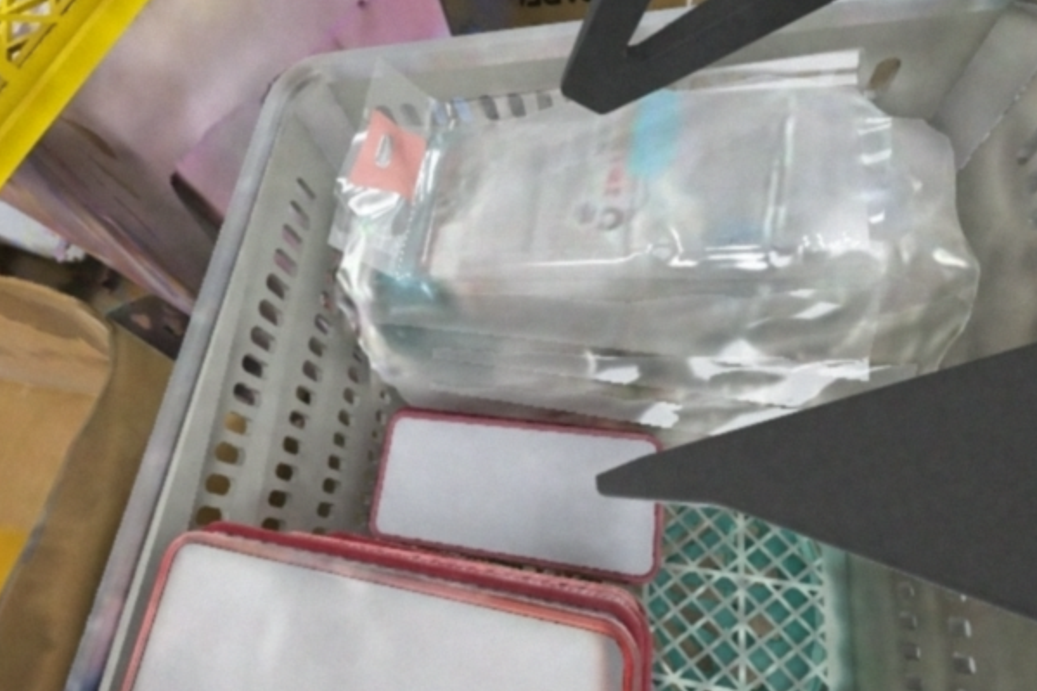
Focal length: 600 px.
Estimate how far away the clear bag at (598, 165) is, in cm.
22.0
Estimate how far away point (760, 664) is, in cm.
35.4
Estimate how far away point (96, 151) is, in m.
0.280
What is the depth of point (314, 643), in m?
0.188
